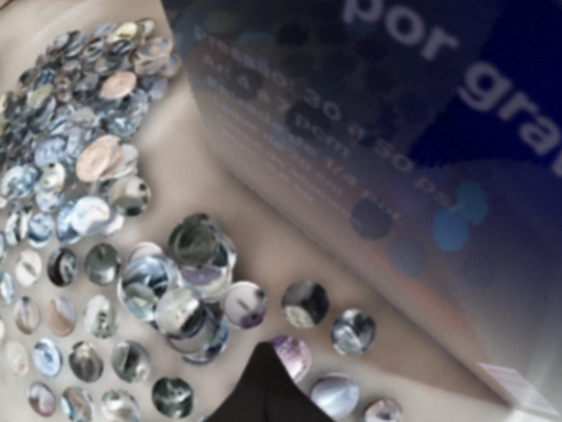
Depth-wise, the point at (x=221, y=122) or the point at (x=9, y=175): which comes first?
The point at (x=221, y=122)
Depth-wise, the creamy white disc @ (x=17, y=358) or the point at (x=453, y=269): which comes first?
The point at (x=453, y=269)
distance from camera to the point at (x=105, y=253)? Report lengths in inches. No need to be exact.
5 inches
